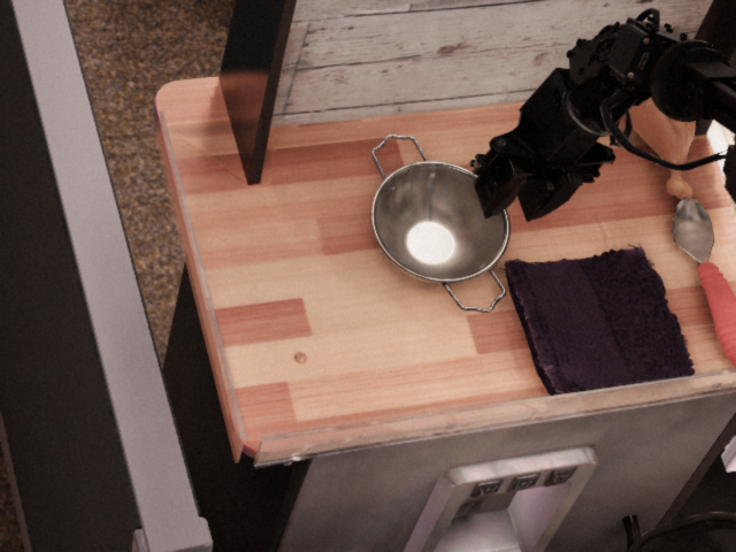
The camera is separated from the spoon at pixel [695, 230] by 1.56 m.
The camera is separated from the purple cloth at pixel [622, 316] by 1.50 m.
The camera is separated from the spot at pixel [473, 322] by 1.49 m.
